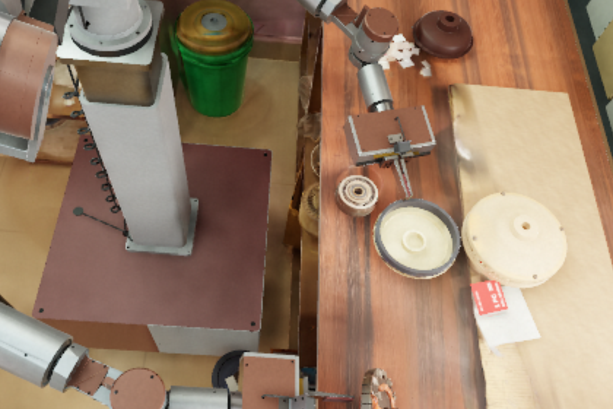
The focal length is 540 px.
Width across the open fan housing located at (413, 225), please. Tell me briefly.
The open fan housing located at (413, 225): about 0.157 m.
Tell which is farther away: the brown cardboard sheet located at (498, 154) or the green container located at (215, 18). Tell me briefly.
The green container sits farther back.
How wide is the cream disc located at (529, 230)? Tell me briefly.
I'd put it at 0.181 m.
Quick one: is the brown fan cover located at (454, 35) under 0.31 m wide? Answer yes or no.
Yes.
